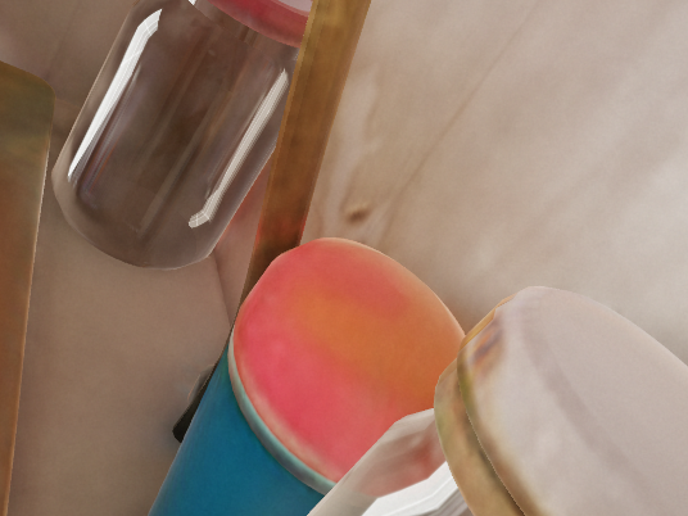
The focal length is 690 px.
Prompt: Which is nearer to the camera, would you say: the surface at [501, 464] or the surface at [258, 339]?
Response: The surface at [501, 464].

Prompt: Which is nearer to the camera, would you say: the surface at [326, 434] or the surface at [506, 352]?
Response: The surface at [506, 352].

Prompt: Which is nearer to the camera, would you say: the surface at [263, 506] or the surface at [552, 320]?
Response: The surface at [552, 320].

Prompt: How far from the camera would you say the surface at [621, 344] is? A rough figure will do.
Response: 13 centimeters.

Prompt: How long would a straight line from the surface at [263, 506] to the surface at [552, 320] be? A rough figure will do.
Response: 11 centimeters.

